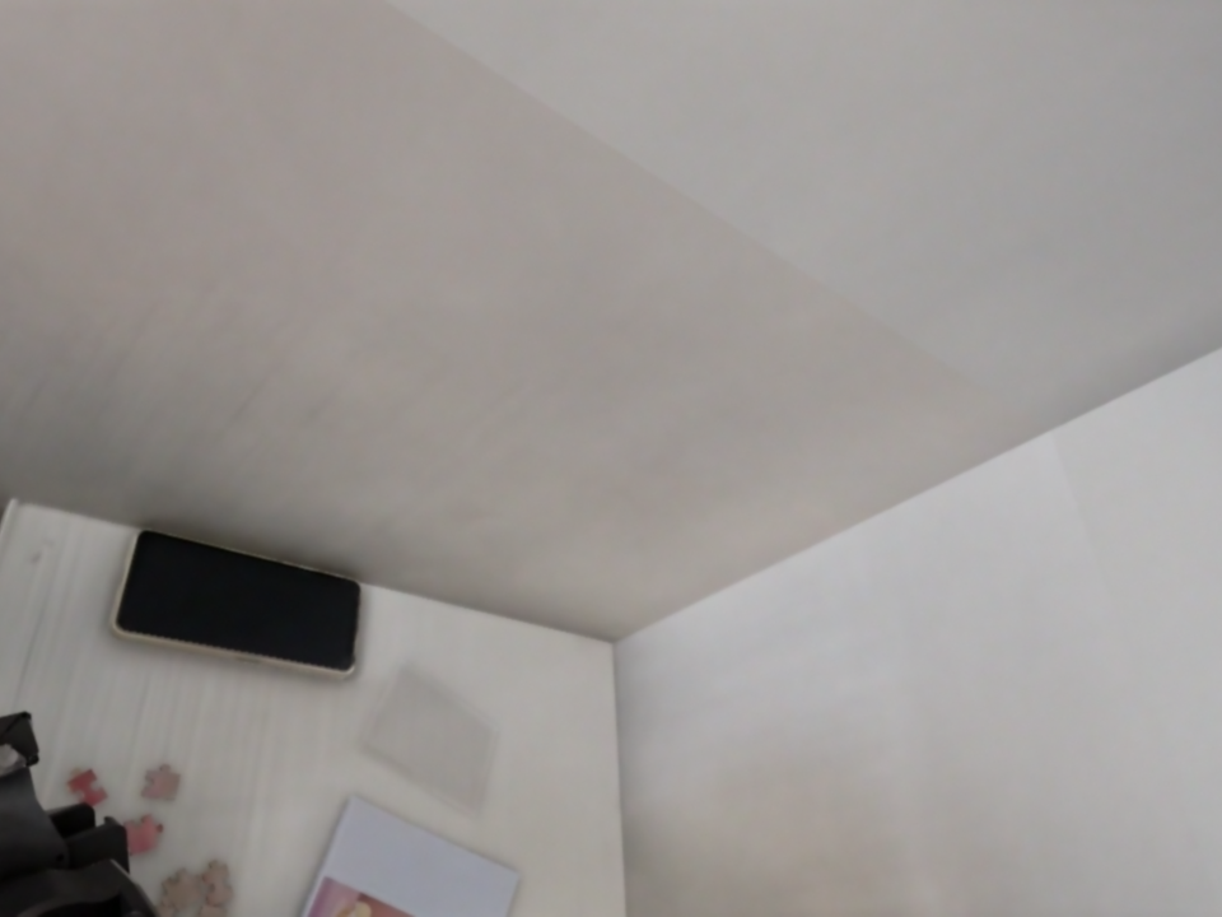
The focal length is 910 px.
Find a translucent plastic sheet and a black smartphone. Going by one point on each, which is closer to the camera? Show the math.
Translucent plastic sheet: at (434, 729), depth ≈ 71.3 cm
Black smartphone: at (201, 608), depth ≈ 62.7 cm
Depths: 62.7 < 71.3
Closer: black smartphone
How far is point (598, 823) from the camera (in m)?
0.779
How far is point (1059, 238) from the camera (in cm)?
45.3
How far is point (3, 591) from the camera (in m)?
0.564
